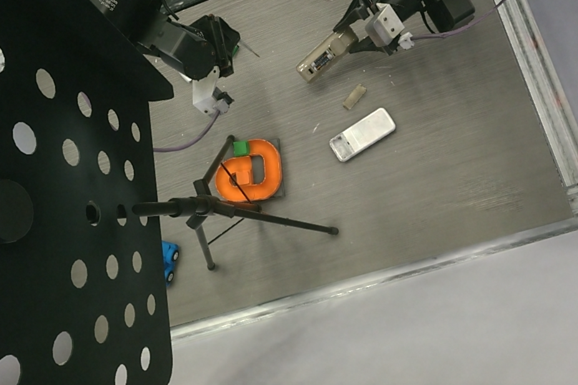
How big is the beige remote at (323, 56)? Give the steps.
Physical size ≈ 13.3 cm
Edge pixels: (301, 76), (353, 30)
Size in the image = √((353 − 301)² + (76 − 30)²) = 69 px
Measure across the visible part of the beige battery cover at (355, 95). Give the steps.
Physical size ≈ 6.1 cm
Edge pixels: (344, 108), (363, 86)
Size in the image = √((363 − 344)² + (108 − 86)²) = 29 px
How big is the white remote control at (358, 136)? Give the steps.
Physical size ≈ 13.5 cm
Edge pixels: (334, 152), (390, 117)
Size in the image = √((390 − 334)² + (152 − 117)²) = 66 px
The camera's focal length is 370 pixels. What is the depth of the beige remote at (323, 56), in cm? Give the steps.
Distance = focal length × physical size / size in the image = 370 × 13.3 / 69 = 71.3 cm
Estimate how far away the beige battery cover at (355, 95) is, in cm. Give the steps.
Distance = focal length × physical size / size in the image = 370 × 6.1 / 29 = 77.8 cm
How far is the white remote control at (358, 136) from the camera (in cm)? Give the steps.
Distance = focal length × physical size / size in the image = 370 × 13.5 / 66 = 75.7 cm
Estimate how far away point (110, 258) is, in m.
0.854
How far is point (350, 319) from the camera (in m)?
0.586
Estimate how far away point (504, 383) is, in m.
0.271
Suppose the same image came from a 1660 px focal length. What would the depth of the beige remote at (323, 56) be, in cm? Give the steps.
Distance = focal length × physical size / size in the image = 1660 × 13.3 / 69 = 320.0 cm
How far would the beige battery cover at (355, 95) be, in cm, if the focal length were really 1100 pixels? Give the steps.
Distance = focal length × physical size / size in the image = 1100 × 6.1 / 29 = 231.4 cm
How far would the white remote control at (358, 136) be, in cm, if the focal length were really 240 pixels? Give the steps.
Distance = focal length × physical size / size in the image = 240 × 13.5 / 66 = 49.1 cm
